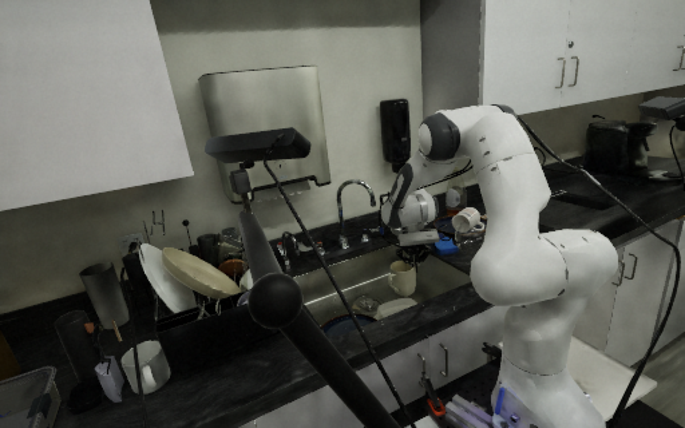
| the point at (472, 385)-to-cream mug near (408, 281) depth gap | 415 millimetres |
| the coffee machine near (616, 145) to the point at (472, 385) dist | 1681 millimetres |
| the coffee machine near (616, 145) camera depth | 1831 millimetres |
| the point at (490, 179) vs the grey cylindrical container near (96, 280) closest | The point at (490, 179) |
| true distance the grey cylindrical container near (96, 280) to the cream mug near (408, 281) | 992 millimetres |
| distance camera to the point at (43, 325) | 1055 millimetres |
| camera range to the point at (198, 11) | 1033 millimetres |
